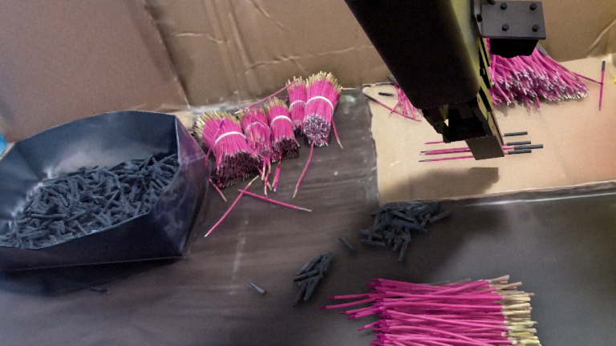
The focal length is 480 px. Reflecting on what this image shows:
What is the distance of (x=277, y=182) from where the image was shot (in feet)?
1.558

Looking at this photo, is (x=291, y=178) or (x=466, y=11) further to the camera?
(x=291, y=178)

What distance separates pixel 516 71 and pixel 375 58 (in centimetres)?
17.1

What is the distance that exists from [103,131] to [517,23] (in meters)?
0.417

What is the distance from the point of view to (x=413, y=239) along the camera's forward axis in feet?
1.247

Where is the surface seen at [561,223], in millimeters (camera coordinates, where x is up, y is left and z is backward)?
(-38, -190, -359)

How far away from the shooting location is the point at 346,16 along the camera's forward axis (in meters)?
0.556

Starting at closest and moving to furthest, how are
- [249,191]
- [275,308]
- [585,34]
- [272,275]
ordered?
[275,308]
[272,275]
[249,191]
[585,34]

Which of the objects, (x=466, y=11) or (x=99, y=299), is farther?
(x=99, y=299)

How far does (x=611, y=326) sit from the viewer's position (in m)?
0.288

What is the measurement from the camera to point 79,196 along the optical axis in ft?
1.639

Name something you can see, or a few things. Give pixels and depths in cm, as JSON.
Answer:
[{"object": "thin pink rod", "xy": [427, 304], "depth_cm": 30.0}, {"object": "loose pink rods", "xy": [276, 179], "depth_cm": 47.9}, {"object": "loose dark gray sleeves", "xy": [420, 207], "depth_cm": 39.9}]

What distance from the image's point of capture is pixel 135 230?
39.0 cm

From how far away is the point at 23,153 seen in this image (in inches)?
21.06

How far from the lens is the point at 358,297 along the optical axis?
348 mm

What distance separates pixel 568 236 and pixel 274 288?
8.69 inches

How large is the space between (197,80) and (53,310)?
0.324 m

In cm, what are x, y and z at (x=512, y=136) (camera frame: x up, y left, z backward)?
(3.4, -19.1, -44.6)
